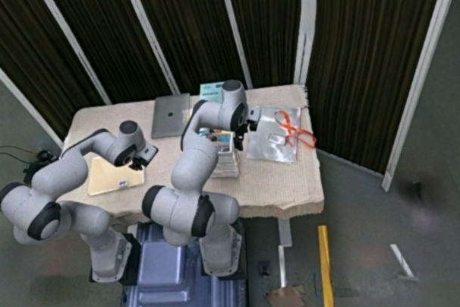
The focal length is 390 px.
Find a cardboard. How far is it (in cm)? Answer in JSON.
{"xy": [279, 299], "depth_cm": 215.1}
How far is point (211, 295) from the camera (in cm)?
190.4
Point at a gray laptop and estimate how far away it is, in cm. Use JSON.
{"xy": [166, 123], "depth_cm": 216.3}
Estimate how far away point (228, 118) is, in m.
1.315
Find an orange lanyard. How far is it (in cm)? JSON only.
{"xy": [285, 140], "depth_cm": 193.9}
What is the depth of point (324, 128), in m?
2.402
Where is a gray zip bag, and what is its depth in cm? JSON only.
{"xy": [257, 150], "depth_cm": 194.4}
